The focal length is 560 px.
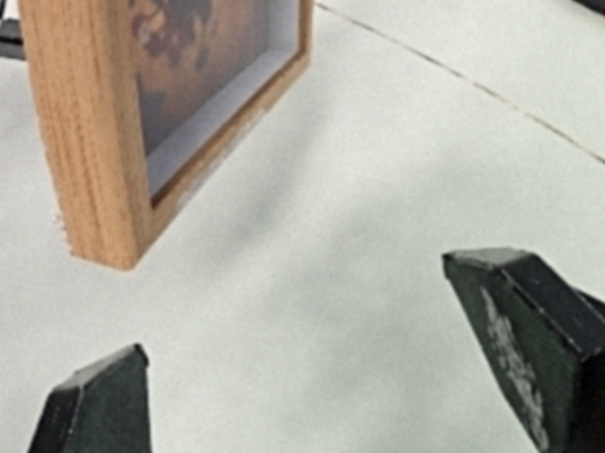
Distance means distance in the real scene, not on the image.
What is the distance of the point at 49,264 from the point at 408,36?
31.5cm

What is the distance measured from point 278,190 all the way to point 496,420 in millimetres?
185

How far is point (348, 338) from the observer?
0.918 ft

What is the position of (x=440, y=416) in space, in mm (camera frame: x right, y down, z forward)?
(66, 90, 250)

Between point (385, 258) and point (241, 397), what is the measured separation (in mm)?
108

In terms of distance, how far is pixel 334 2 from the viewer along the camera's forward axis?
463mm

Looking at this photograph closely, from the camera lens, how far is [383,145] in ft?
1.167

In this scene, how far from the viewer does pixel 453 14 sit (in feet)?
1.435

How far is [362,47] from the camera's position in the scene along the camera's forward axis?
1.376 feet

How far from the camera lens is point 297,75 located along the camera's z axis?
0.261 m

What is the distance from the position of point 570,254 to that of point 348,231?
13.0cm

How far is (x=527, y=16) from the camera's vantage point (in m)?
0.429

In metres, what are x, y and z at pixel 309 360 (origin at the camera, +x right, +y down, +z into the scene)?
(0.004, 0.067, 0.275)

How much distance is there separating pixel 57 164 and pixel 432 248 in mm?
219

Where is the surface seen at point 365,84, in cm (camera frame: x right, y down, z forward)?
(4.6, -10.1, 39.2)

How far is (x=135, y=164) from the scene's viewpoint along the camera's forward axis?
0.456 ft

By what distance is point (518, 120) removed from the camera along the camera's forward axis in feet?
1.175

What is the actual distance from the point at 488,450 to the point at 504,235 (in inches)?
4.84
